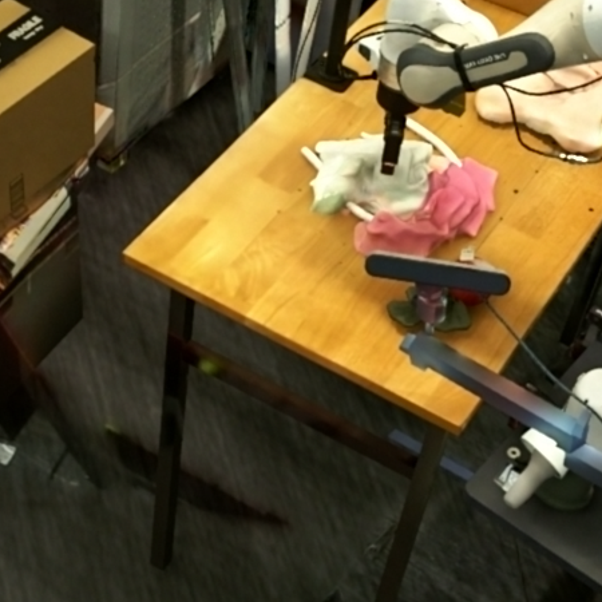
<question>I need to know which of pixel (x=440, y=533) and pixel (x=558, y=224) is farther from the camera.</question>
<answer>Pixel (x=440, y=533).</answer>
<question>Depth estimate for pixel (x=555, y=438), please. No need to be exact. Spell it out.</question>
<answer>Six feet.</answer>
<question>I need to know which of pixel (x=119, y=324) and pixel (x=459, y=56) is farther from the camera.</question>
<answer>Pixel (x=119, y=324).</answer>
